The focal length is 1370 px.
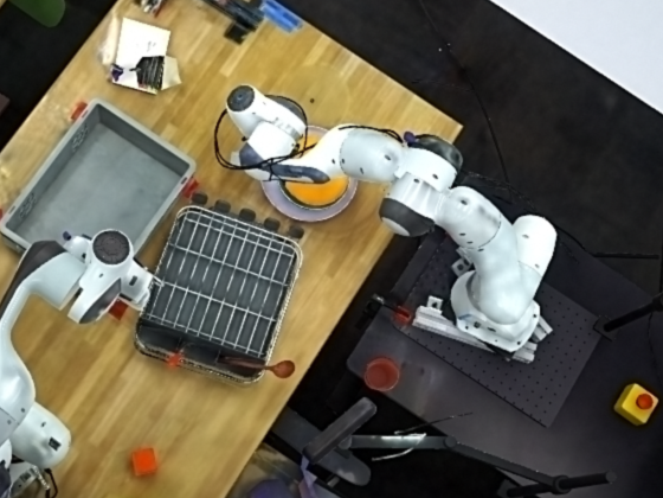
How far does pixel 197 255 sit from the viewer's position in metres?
3.28

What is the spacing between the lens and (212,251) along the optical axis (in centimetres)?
329.3

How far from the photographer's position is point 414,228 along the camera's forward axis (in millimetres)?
2794

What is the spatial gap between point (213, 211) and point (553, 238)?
0.84m

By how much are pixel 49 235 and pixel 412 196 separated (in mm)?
967

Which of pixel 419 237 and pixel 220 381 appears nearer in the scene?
pixel 220 381

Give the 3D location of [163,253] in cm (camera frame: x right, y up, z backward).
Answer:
(-38.9, -1.0, -317.8)

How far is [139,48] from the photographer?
3.39 m

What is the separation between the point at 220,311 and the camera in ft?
10.62

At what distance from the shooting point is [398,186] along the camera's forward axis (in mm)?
2802

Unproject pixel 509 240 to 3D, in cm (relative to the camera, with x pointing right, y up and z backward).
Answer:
(37.3, 1.9, -287.1)

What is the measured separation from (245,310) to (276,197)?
0.30 m

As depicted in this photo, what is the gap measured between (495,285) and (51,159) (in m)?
1.07

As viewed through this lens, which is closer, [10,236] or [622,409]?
[10,236]

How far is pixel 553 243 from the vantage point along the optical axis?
3.00 m

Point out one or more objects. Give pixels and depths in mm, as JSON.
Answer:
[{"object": "stop button", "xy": [632, 410], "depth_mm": 3337}, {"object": "white paper", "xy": [137, 43], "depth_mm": 3390}]

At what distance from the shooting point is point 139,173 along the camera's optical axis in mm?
3330

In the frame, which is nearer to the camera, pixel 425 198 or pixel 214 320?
pixel 425 198
